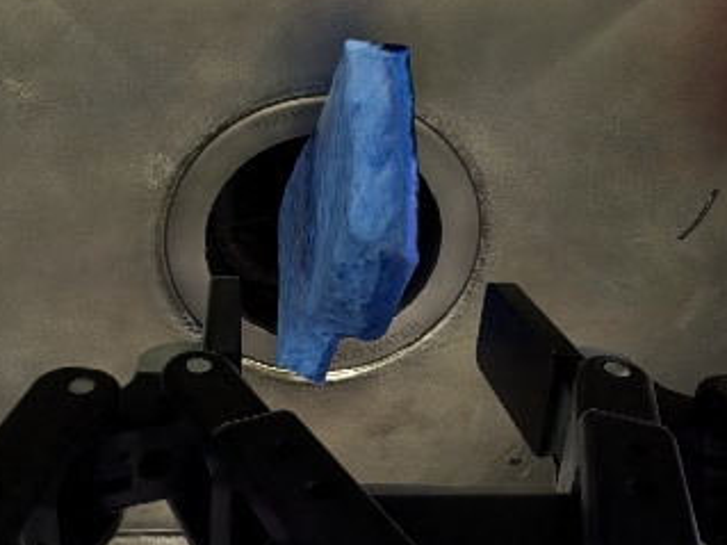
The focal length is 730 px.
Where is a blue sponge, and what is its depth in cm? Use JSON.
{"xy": [347, 236], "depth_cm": 17.0}
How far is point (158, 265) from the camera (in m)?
0.269
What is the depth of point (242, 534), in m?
0.100
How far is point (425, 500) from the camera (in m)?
0.097
